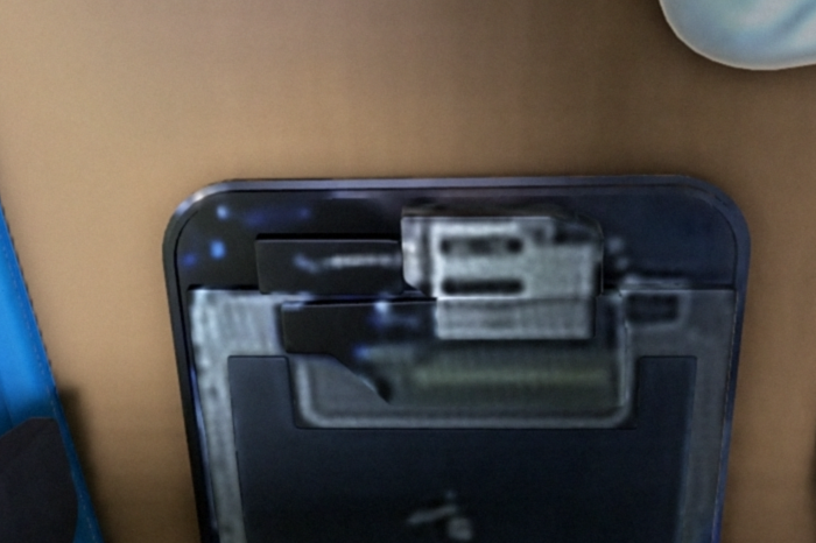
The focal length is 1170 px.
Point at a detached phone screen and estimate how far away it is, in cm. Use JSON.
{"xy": [522, 341], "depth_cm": 13.0}
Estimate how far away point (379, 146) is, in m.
0.125
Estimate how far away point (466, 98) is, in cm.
12.3
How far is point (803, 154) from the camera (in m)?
0.125
